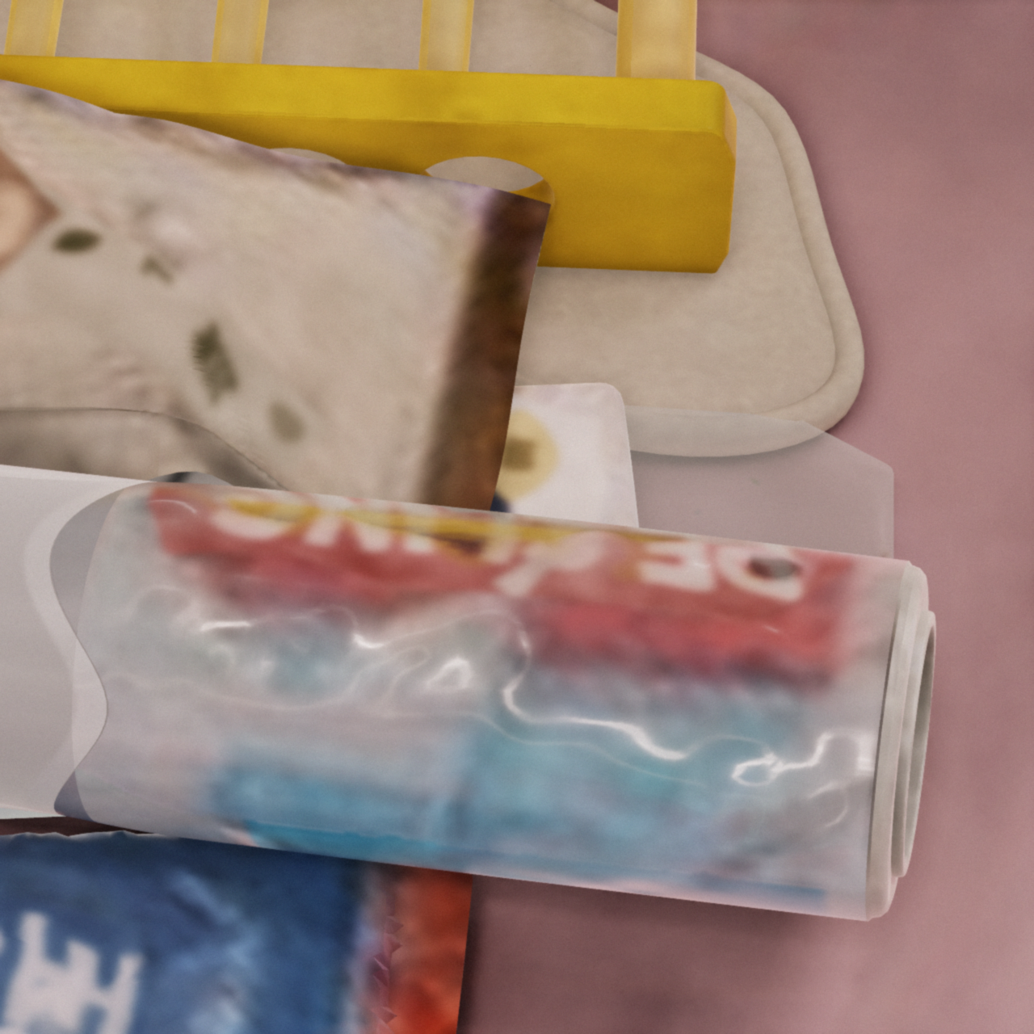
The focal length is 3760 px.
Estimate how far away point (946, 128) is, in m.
0.62
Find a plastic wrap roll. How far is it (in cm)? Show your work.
Location: (528, 726)
Edges: (432, 869), (475, 509)
Size in the image = √((475 − 432)² + (869 − 509)²) = 363 px
Physical size ≈ 4.7 cm
Distance = focal length × physical size ÷ size in the image = 3760 × 4.7 ÷ 363 = 48.7 cm
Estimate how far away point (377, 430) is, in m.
0.55
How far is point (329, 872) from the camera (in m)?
0.51
